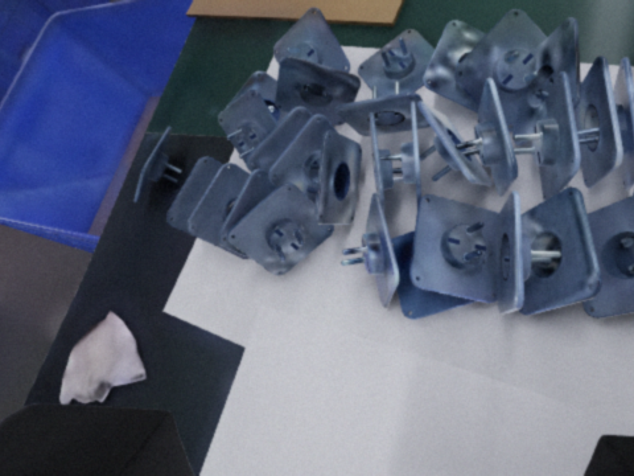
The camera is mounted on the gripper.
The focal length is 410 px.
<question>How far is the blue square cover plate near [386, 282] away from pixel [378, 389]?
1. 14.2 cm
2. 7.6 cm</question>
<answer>2. 7.6 cm</answer>
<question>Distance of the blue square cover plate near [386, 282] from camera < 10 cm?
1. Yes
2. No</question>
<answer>2. No</answer>
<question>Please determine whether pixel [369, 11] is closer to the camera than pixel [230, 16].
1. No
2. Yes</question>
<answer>2. Yes</answer>
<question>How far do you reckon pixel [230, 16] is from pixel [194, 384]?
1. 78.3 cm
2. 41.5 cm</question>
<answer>2. 41.5 cm</answer>
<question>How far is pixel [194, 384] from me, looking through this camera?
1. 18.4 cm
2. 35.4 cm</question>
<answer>2. 35.4 cm</answer>
